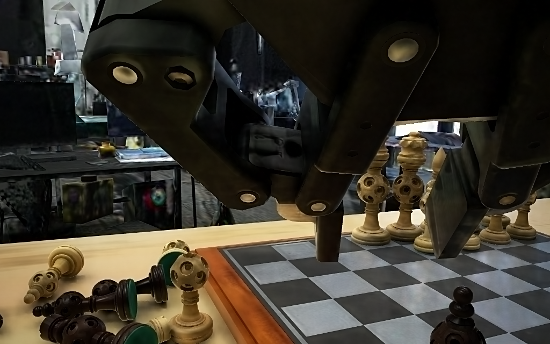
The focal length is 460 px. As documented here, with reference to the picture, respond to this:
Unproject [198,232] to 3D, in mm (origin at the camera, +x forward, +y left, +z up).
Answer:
(534, 89, -71)

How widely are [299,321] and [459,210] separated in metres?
0.18

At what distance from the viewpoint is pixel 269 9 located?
0.07 meters

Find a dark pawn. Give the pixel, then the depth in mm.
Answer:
(122, 302), 315 mm

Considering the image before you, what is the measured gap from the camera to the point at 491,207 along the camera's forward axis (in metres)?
0.12

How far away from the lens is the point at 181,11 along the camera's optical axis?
8.0 centimetres

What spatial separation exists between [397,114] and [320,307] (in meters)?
0.25

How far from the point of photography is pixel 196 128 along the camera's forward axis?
0.09 m

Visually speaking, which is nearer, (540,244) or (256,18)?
(256,18)

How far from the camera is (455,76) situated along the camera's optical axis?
0.280 ft

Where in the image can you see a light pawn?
(74, 262)

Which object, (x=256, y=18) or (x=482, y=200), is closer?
(x=256, y=18)

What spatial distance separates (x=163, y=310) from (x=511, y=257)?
1.013 feet

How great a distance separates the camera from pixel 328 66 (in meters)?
0.08

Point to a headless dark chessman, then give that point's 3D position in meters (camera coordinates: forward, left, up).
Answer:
[150, 285], at (0.346, 0.094, -0.086)

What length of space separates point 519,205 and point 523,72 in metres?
0.07

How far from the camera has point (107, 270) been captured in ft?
1.37

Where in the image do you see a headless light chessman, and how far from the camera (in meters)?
[192,325], 0.302 meters

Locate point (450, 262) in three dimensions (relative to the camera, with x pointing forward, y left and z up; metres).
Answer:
(0.400, -0.154, -0.079)

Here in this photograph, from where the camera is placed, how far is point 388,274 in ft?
1.21

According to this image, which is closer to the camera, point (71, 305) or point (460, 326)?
point (460, 326)
